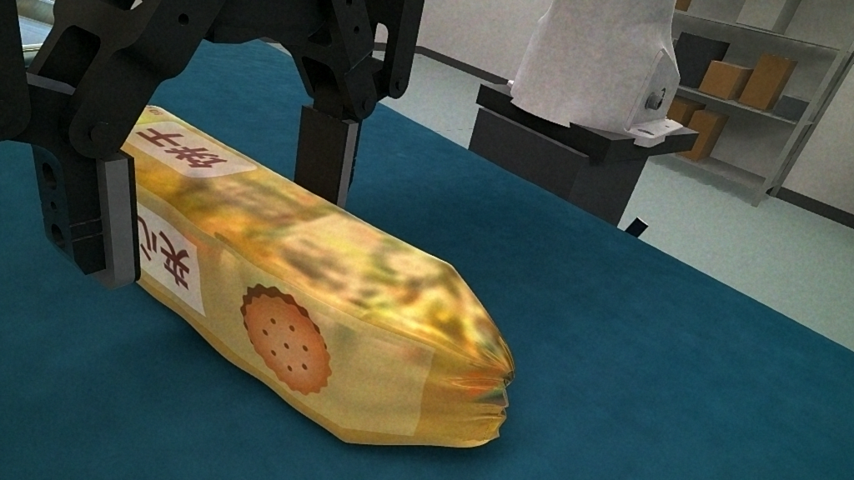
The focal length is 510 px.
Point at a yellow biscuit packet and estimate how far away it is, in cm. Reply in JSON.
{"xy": [303, 302], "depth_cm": 12.6}
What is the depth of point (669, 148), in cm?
55.9
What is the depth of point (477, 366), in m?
0.128
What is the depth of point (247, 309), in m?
0.139
